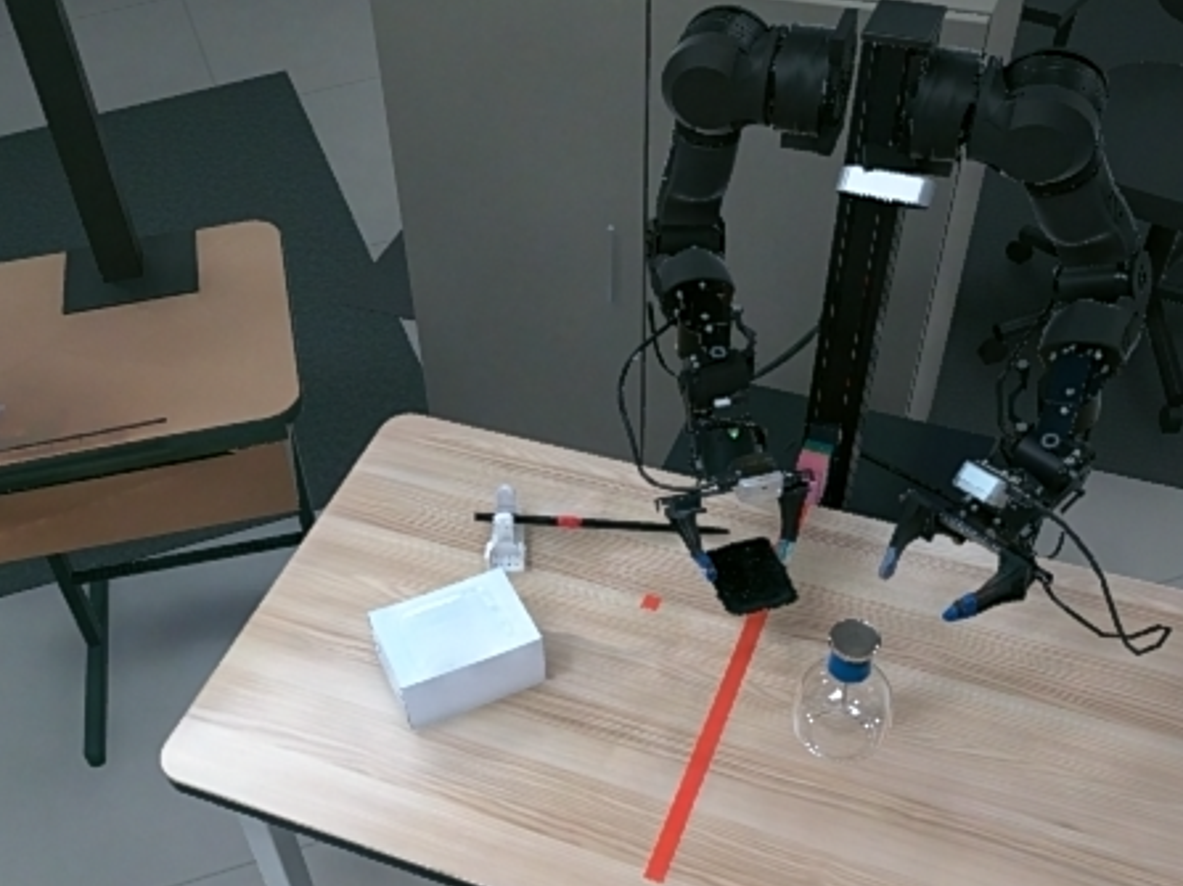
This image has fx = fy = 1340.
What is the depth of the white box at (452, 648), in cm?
139.2
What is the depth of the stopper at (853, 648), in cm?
129.9
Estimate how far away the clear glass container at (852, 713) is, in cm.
127.2
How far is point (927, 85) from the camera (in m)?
1.22
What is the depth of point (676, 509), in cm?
137.6
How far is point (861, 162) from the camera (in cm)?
128.8
